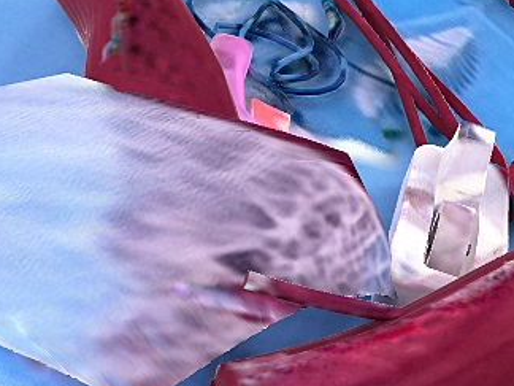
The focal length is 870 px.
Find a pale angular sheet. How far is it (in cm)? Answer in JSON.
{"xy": [18, 200], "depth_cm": 39.4}
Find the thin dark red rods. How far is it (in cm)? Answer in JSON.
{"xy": [373, 26], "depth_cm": 61.0}
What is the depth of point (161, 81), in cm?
43.8
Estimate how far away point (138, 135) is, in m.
0.410
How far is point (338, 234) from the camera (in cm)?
38.6
